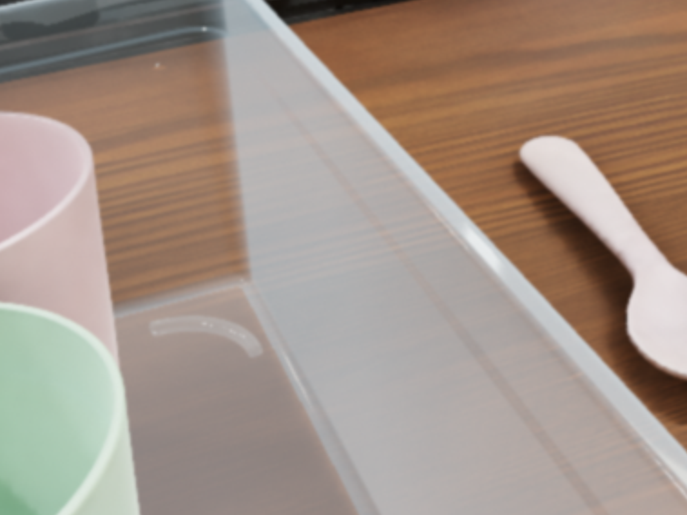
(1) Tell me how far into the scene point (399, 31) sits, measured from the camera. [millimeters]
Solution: Maybe 524 millimeters.
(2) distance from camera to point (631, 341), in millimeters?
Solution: Approximately 293 millimeters.
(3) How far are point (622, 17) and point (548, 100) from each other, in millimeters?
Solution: Best guess: 100 millimeters.
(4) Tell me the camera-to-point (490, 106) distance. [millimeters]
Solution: 444 millimeters.
